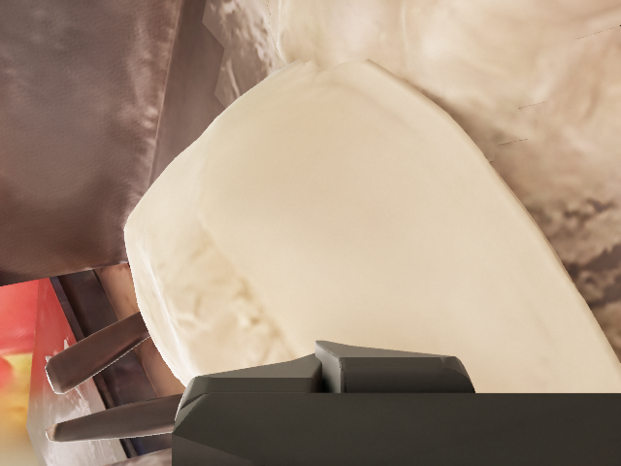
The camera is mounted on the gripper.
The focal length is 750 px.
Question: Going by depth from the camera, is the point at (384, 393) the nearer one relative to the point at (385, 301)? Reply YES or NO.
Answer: YES

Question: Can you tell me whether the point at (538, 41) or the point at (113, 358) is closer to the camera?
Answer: The point at (538, 41)

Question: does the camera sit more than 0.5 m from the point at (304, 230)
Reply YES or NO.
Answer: NO

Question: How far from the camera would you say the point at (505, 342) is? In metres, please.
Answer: 0.265 m

